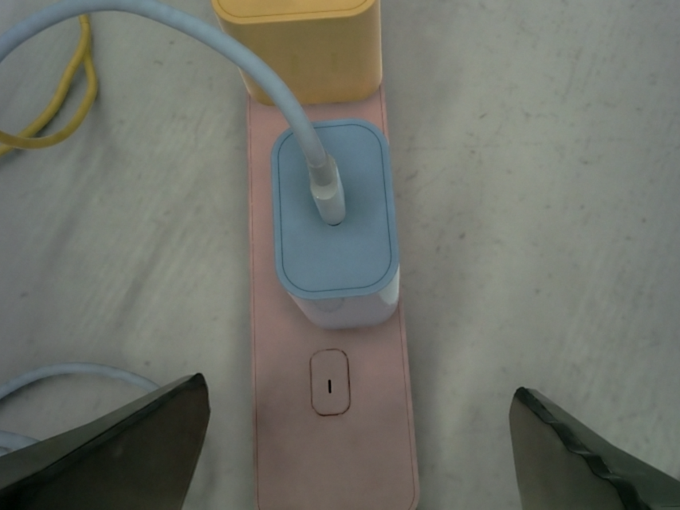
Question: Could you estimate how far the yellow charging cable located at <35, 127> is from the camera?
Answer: 227 millimetres.

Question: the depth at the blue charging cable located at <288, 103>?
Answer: 108 millimetres.

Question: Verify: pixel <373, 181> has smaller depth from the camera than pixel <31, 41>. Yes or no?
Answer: Yes.

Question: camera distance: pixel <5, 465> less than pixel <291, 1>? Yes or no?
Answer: Yes.

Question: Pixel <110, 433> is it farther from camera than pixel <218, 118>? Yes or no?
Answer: No.

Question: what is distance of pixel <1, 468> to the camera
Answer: 88 millimetres.

